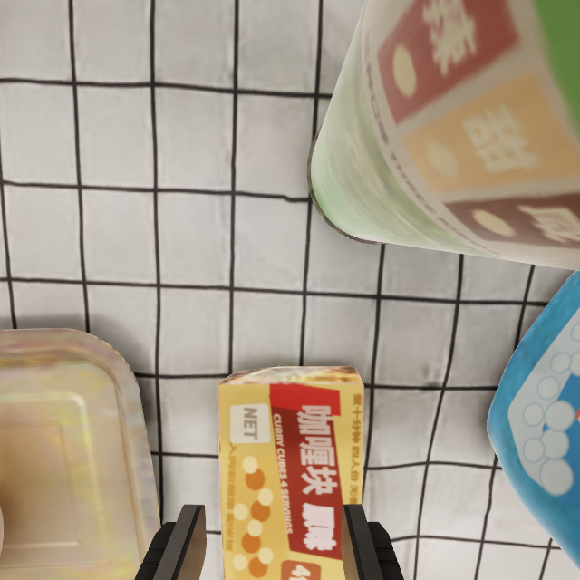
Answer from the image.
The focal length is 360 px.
the spot at pixel (65, 396) z-depth:
19.1 cm.
depth of the spot at pixel (411, 61):
3.7 cm.
farther of the spot at pixel (93, 454) and the spot at pixel (536, 479):
The spot at pixel (93, 454).
range to the spot at pixel (552, 416):
14.7 cm.
the spot at pixel (65, 396) to the spot at pixel (411, 61) dist:
21.7 cm.
